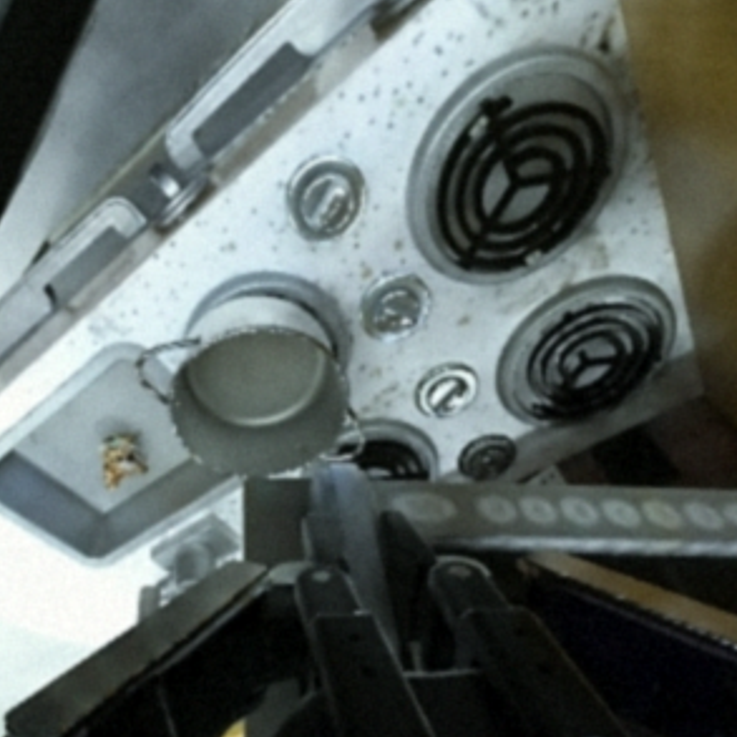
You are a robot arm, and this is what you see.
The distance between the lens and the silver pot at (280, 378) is 462 mm.
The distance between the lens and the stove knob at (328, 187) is 409 mm.
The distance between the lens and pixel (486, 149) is 413 mm.
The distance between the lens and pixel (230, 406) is 465 mm.
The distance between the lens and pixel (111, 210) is 518 mm.
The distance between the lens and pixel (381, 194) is 431 mm.
